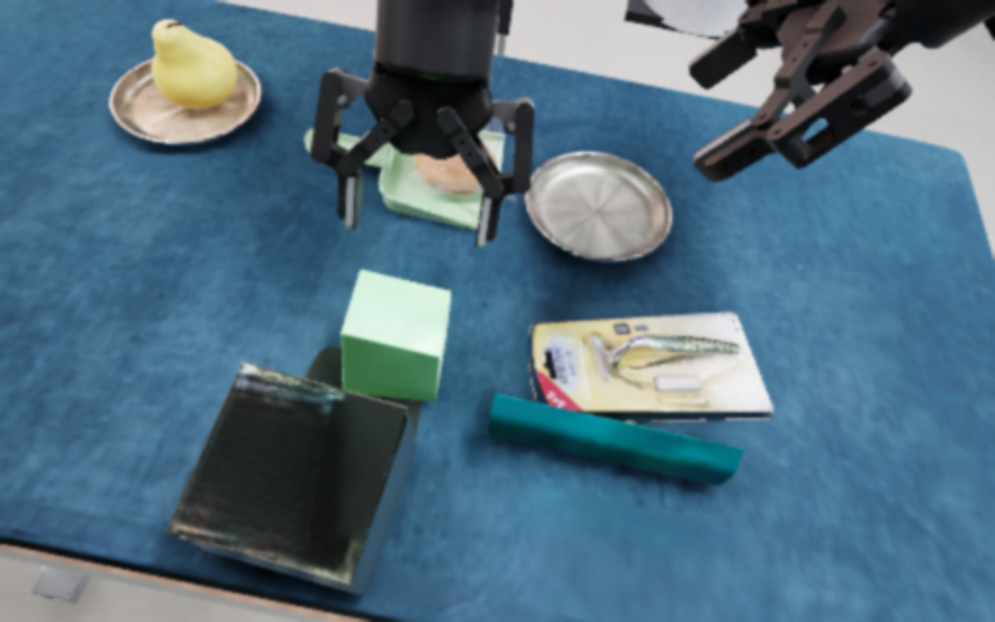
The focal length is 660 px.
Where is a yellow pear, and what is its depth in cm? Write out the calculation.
Position in the image: (183, 51)
Endpoints: (194, 33), (194, 108)
Size in pixels = 108 - 33 = 75 px
True size ≈ 6.7 cm
Depth = focal length * true size / size in pixels = 660 * 6.7 / 75 = 59.0 cm
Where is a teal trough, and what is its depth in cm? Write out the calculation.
Position in the image: (716, 471)
Endpoints: (491, 414), (736, 468)
Size in pixels = sqrt((736 - 491)^2 + (468 - 414)^2) = 251 px
True size ≈ 17.0 cm
Depth = focal length * true size / size in pixels = 660 * 17.0 / 251 = 44.7 cm
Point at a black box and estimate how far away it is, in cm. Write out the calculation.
Position in the image: (335, 473)
Endpoints: (212, 428), (400, 491)
Size in pixels = sqrt((400 - 212)^2 + (491 - 428)^2) = 198 px
True size ≈ 12.0 cm
Depth = focal length * true size / size in pixels = 660 * 12.0 / 198 = 40.0 cm
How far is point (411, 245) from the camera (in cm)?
58.6
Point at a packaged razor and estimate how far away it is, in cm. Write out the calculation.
Position in the image: (644, 370)
Endpoints: (534, 365), (755, 365)
Size in pixels = 755 - 534 = 221 px
True size ≈ 18.4 cm
Depth = focal length * true size / size in pixels = 660 * 18.4 / 221 = 55.0 cm
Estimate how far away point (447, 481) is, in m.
0.471
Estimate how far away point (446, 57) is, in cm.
38.5
